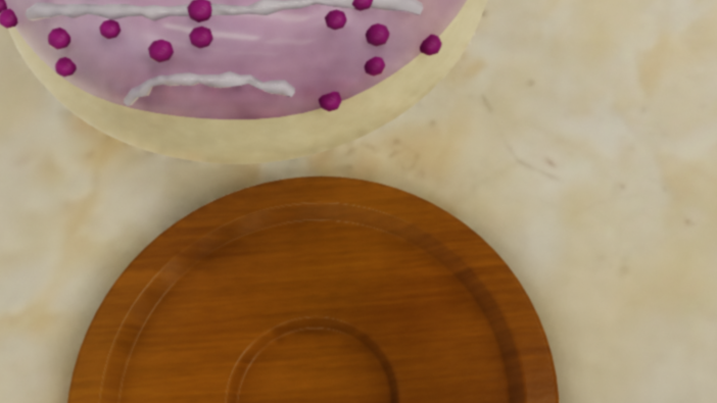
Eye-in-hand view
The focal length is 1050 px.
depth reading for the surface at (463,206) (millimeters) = 261
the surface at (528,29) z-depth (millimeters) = 285
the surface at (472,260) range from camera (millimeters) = 240
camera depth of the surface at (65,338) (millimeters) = 250
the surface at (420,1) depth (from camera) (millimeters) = 123
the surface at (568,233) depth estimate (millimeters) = 256
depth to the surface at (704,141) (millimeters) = 266
